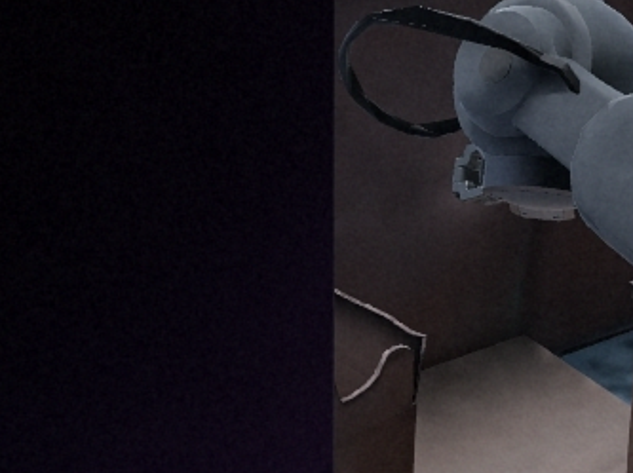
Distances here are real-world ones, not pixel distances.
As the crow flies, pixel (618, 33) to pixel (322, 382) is 22 cm.
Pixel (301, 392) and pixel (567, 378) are 75 cm apart.
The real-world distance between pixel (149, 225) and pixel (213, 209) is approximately 3 cm.
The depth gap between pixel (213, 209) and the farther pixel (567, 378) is 78 cm.
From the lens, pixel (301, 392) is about 74 cm away.
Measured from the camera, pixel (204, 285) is 69 cm away.
